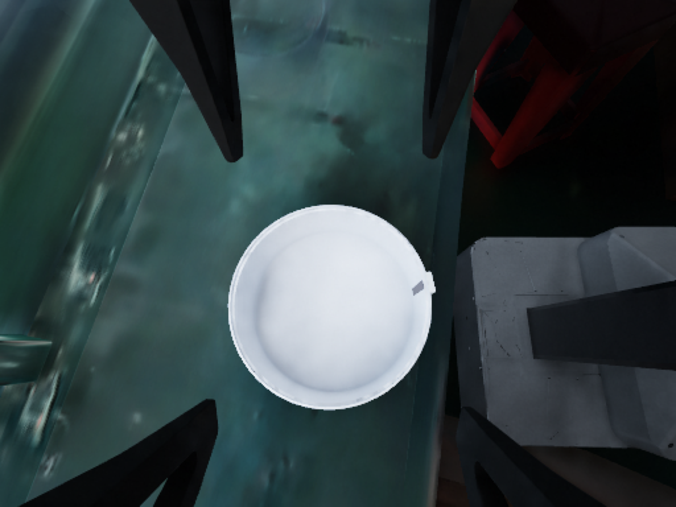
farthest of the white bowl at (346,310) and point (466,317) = point (466,317)
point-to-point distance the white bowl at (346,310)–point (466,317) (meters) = 0.656
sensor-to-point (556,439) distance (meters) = 0.734
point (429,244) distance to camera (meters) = 0.363
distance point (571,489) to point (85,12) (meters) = 0.712
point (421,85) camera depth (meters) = 0.421
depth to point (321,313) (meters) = 0.342
